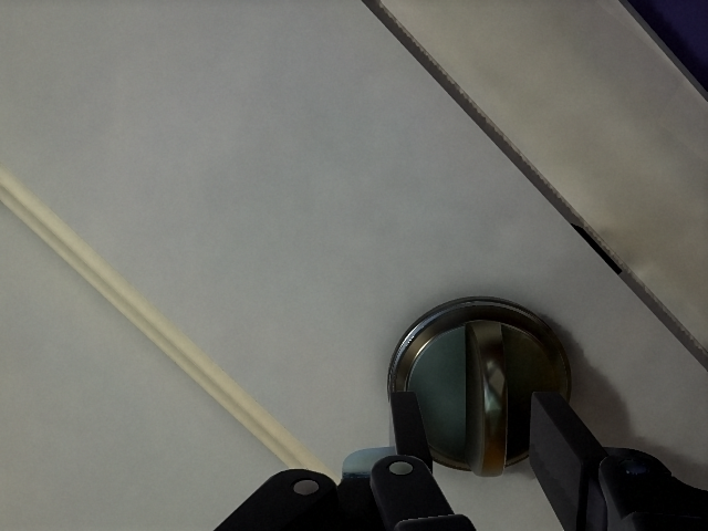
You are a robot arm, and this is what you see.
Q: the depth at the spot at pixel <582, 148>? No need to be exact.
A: 0.20 m.
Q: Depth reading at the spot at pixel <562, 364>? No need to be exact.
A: 0.21 m.
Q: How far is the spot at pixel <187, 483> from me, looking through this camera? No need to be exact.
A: 0.24 m.
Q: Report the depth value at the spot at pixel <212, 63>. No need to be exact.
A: 0.20 m.
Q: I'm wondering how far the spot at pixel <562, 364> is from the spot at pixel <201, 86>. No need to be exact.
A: 0.15 m.
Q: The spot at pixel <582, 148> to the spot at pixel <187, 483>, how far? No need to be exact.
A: 0.19 m.
